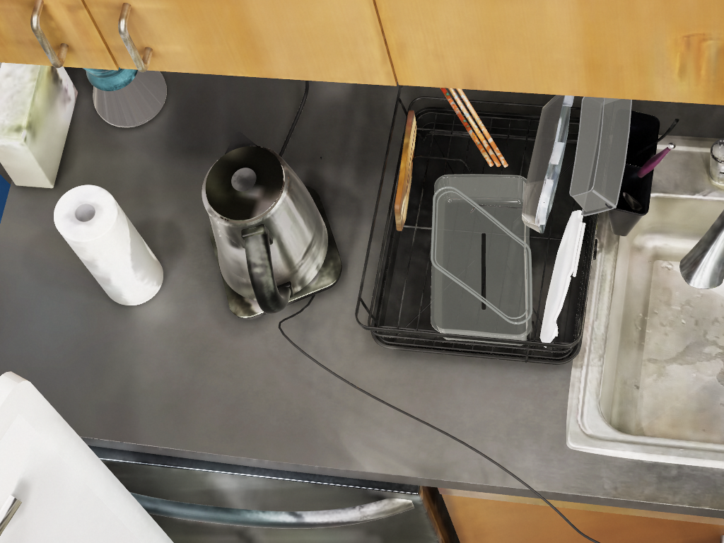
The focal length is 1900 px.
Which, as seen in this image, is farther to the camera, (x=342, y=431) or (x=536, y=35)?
(x=342, y=431)

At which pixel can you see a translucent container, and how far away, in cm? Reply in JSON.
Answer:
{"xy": [556, 118], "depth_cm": 257.8}

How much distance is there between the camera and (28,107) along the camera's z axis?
2.749 metres

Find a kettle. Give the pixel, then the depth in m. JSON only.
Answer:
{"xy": [251, 228], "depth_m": 2.535}

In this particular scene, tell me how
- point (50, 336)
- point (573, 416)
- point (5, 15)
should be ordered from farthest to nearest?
point (50, 336) > point (573, 416) > point (5, 15)

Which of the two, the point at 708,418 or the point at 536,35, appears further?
the point at 708,418

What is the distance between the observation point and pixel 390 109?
2.834 metres

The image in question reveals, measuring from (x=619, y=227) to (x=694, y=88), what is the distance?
475mm

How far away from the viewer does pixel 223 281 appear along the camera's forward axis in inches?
107.94

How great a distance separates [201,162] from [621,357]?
0.688 metres

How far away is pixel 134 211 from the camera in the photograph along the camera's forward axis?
2.830m

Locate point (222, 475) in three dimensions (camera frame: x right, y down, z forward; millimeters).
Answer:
(-198, 289, 2689)

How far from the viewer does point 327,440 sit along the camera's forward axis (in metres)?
2.625

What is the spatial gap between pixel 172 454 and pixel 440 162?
571mm

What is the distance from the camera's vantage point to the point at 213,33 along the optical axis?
221.4 cm

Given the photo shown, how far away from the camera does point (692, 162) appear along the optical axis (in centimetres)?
271.4

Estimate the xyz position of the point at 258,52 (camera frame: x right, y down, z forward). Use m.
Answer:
(-0.122, -0.258, 2.237)

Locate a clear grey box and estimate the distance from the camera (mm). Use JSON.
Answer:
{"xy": [601, 114], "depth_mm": 2559}

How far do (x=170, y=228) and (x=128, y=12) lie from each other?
2.204 ft

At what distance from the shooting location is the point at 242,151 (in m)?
2.573
